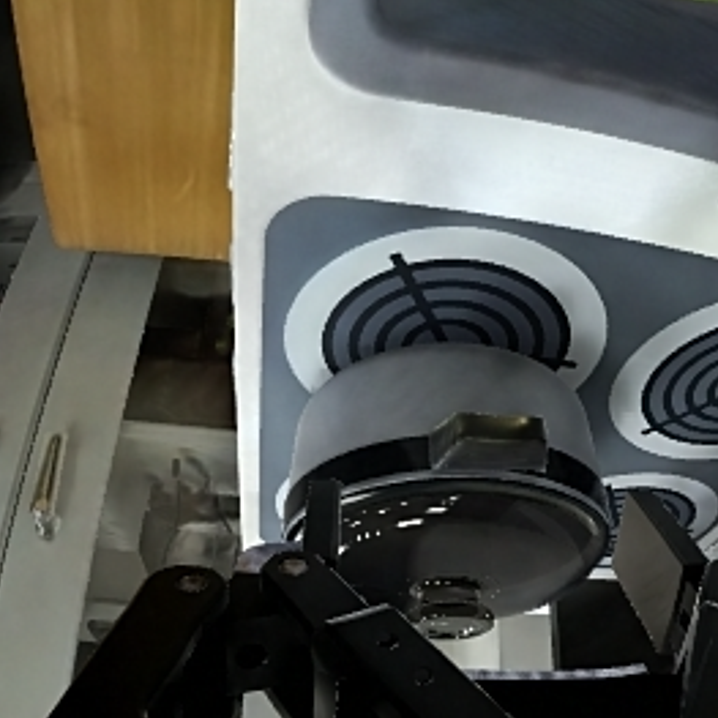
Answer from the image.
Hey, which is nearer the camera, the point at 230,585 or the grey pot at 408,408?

The point at 230,585 is closer to the camera.

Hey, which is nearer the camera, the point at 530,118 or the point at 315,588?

The point at 315,588 is closer to the camera.

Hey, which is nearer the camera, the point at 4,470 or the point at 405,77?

The point at 405,77 is closer to the camera.

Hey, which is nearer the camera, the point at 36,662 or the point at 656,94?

The point at 656,94 is closer to the camera.

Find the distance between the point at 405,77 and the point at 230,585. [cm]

Estimated: 12.8 centimeters.

